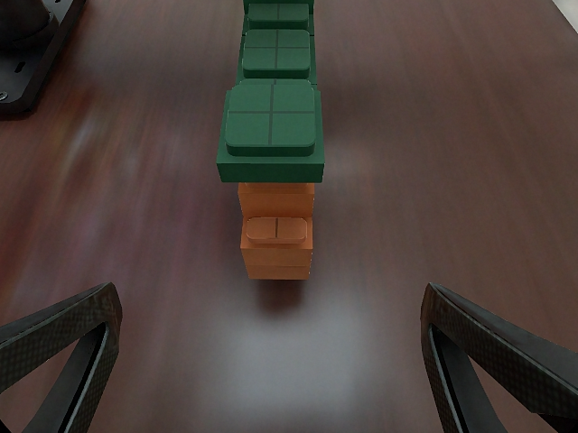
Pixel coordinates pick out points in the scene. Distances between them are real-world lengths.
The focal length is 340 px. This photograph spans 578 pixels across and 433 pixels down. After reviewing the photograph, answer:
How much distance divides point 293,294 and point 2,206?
212 millimetres

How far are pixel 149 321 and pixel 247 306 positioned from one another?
0.185ft

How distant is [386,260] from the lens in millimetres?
214

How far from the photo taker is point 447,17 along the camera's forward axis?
0.355 m

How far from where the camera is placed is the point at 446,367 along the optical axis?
0.092 m

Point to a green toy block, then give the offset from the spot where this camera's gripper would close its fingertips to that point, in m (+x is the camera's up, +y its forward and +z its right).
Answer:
[291,131], offset (0.051, -0.009, 0.007)

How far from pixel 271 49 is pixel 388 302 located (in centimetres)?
15.0

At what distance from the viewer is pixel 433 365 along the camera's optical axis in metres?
0.094

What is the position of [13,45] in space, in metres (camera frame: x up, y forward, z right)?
(0.150, 0.296, -0.242)

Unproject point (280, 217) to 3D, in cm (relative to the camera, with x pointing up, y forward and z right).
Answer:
(-0.1, 14.8, -0.4)

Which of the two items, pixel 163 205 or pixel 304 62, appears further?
pixel 163 205

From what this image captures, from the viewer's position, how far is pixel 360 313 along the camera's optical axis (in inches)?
7.74

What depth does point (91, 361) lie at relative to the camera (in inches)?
3.71

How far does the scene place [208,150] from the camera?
0.261 meters

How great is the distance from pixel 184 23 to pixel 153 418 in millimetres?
355

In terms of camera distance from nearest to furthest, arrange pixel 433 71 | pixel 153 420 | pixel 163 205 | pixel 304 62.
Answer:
pixel 304 62 → pixel 153 420 → pixel 163 205 → pixel 433 71

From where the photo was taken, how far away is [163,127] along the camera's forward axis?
0.273 meters

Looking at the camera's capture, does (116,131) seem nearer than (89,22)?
Yes
